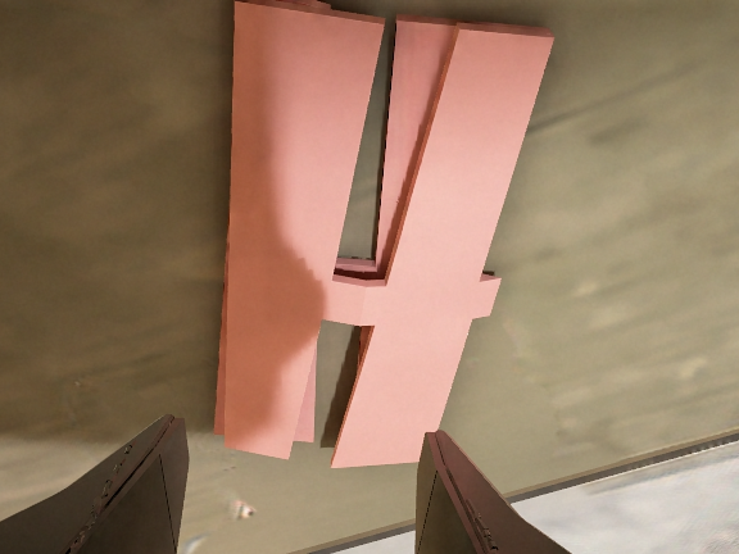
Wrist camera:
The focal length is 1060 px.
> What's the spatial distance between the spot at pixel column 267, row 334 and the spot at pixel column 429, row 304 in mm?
32 millimetres.
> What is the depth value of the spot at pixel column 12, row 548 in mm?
92 millimetres.
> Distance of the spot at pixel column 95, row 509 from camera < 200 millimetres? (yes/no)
Yes.
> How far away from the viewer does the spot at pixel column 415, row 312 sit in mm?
198 millimetres.
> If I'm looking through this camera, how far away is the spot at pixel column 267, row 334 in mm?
203 millimetres.
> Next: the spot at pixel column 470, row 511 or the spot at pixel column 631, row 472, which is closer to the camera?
The spot at pixel column 470, row 511.
